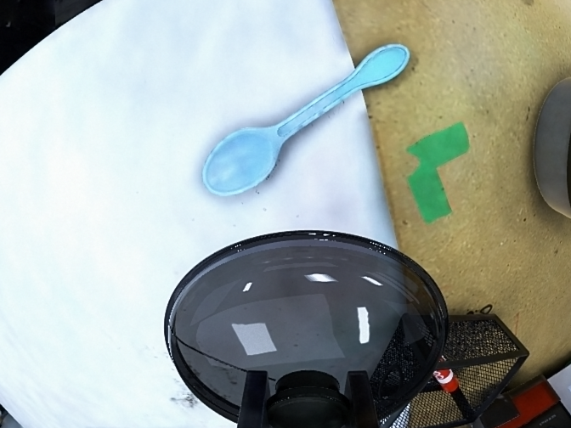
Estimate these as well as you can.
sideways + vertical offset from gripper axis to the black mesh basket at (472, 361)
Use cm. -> right 11.8 centimetres and down 6.0 centimetres
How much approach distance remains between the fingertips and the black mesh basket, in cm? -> approximately 5.2 centimetres
